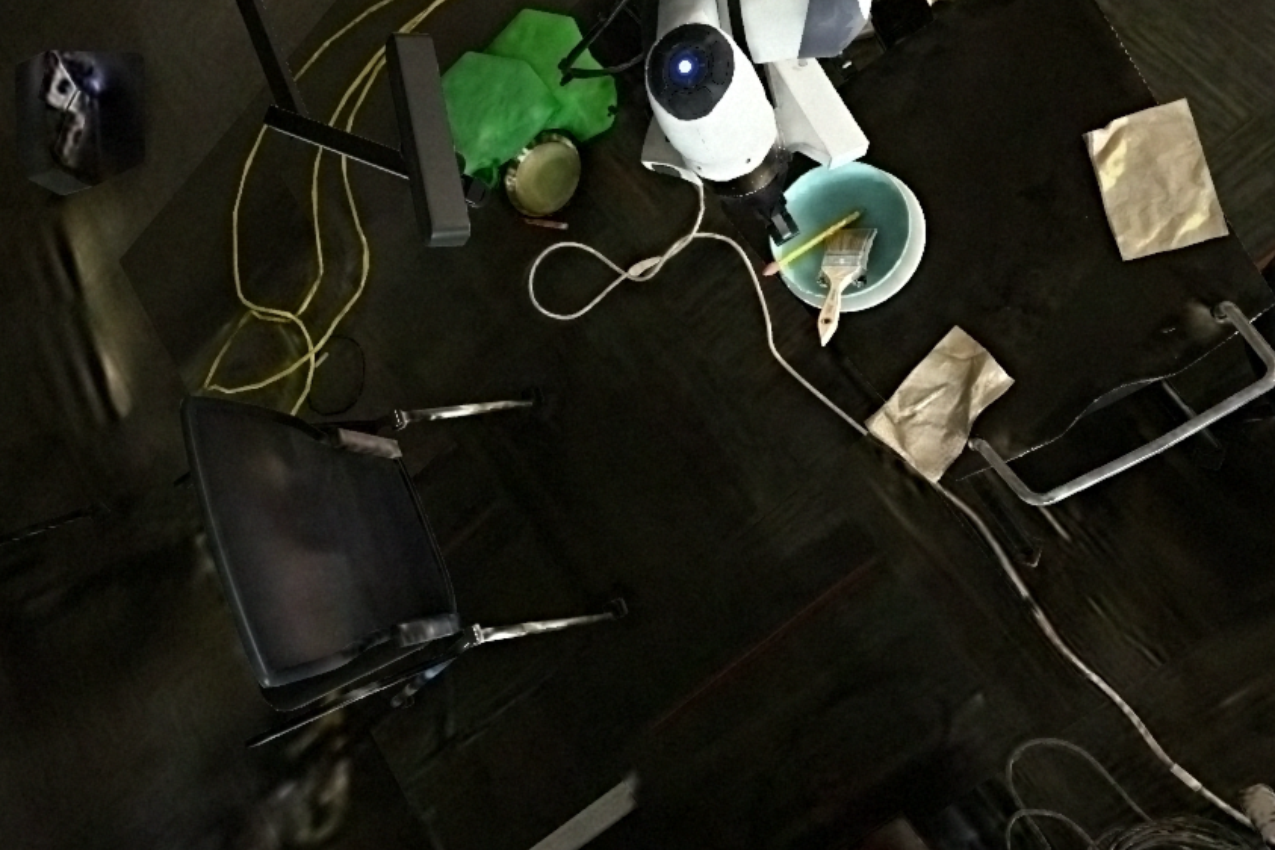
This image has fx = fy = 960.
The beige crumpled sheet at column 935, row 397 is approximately 9.5 cm in width.
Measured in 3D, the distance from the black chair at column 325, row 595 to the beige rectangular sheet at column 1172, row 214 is 123.6 cm.
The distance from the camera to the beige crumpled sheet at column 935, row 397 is 115.2 cm.
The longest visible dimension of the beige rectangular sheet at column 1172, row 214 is 16.5 cm.
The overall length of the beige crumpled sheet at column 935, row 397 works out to 15.8 cm.
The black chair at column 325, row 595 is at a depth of 146.8 cm.
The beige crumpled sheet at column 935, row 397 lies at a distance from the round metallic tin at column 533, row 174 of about 135.3 cm.
